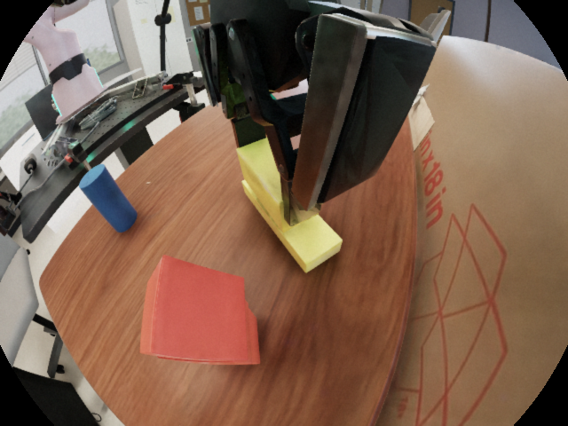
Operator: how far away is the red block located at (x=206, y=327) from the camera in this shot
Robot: 0.05 m.
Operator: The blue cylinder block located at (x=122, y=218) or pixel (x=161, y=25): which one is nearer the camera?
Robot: The blue cylinder block located at (x=122, y=218).
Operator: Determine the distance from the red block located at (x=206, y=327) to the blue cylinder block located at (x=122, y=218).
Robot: 0.16 m.
